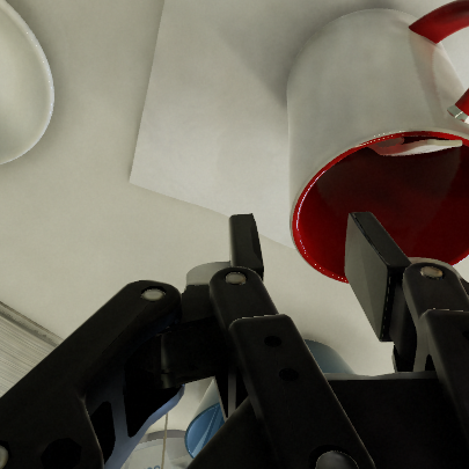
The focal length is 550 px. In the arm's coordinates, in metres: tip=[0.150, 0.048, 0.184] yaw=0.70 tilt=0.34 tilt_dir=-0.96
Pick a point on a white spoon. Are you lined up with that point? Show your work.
White spoon: at (430, 145)
Where the gripper would land: (267, 25)
Offset right in the image ≈ 0.044 m
Offset up in the image ≈ 0.015 m (as if seen from straight overhead; perspective puts the point's pixel below the landing spot)
Image right, in the arm's axes = (cos(yaw), sin(yaw)) = (cos(0.70), sin(0.70)) = (0.765, 0.644)
Image up, in the arm's axes = (-sin(yaw), cos(yaw)) = (-0.644, 0.765)
Move = offset right × image right + offset up × image up = 0.044 × (0.765, 0.644) + 0.015 × (-0.644, 0.765) = (0.024, 0.040) m
Target = tip + move = (0.150, 0.048) + (0.024, 0.040) = (0.174, 0.088) m
Length of the move = √(0.024² + 0.040²) = 0.047 m
Lined up (within 0.02 m)? 0.047 ≥ 0.02, so no
